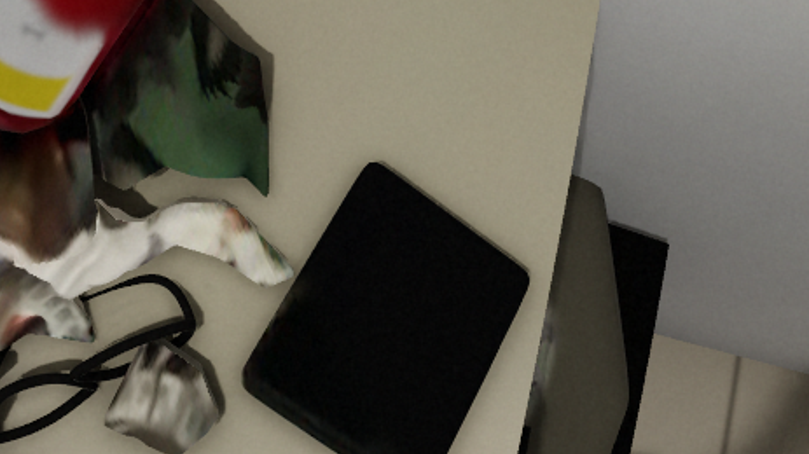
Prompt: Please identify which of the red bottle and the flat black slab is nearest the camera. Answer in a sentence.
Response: For the red bottle versus the flat black slab, closer to the camera is the red bottle.

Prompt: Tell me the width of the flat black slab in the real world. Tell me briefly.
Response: Edge to edge, the flat black slab spans 0.112 m.

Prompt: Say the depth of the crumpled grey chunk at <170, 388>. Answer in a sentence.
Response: The distance from the camera to the crumpled grey chunk at <170, 388> comes out to 0.418 m.

